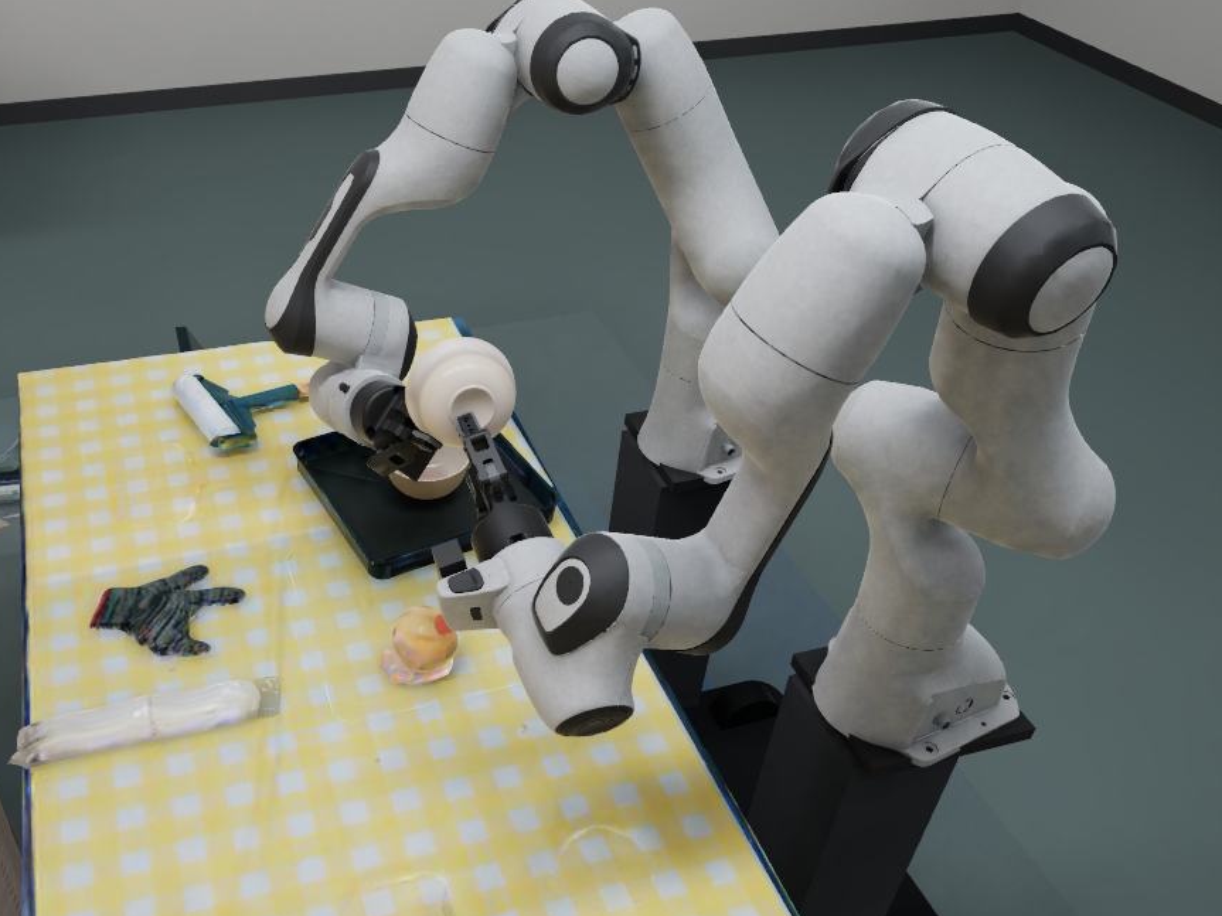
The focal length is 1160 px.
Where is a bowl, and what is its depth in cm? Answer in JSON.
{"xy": [450, 381], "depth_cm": 115.9}
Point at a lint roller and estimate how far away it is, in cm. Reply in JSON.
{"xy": [217, 421], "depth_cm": 163.8}
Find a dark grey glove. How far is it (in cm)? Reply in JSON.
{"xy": [153, 615], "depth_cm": 137.6}
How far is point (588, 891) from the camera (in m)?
1.12
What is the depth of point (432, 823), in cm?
118.0
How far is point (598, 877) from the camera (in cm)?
113.6
